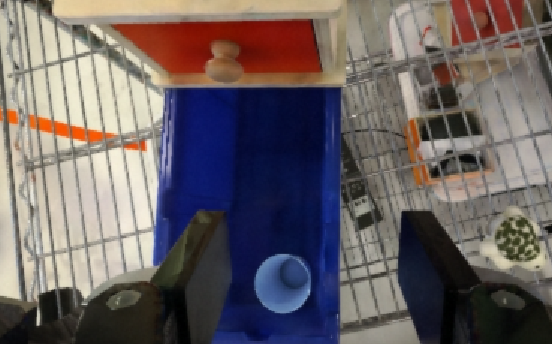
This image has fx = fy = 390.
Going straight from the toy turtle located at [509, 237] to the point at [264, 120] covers two hundred seventy-six millimetres.
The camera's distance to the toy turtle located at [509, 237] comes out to three hundred fifty-one millimetres.
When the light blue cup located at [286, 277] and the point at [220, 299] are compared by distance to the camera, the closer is the point at [220, 299].
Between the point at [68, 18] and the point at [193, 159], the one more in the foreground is the point at [68, 18].
